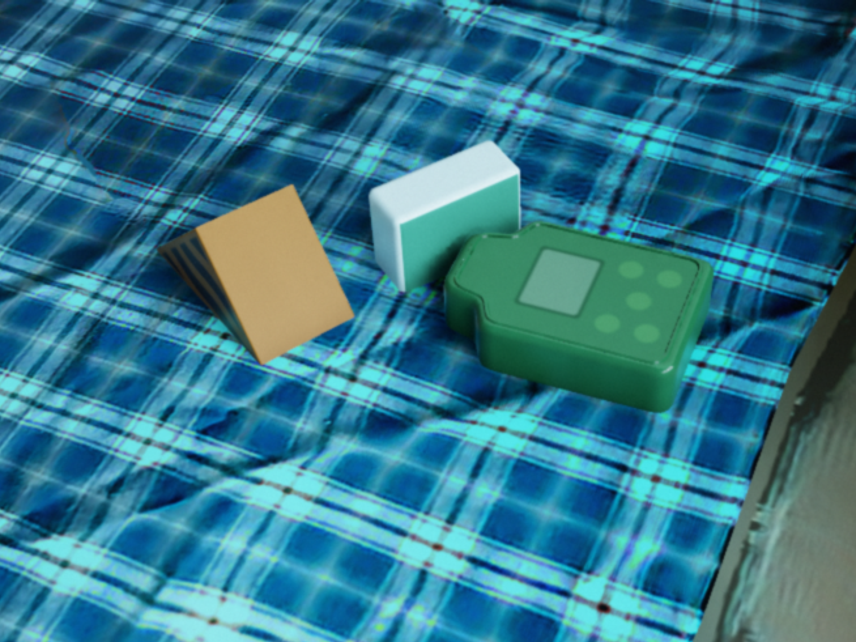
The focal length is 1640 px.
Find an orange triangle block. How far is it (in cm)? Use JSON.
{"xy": [277, 279], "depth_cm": 41.8}
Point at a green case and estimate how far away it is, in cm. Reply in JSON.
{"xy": [593, 284], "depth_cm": 41.1}
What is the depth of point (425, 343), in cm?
42.0
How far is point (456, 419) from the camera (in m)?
0.403
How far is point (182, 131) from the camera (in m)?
0.480
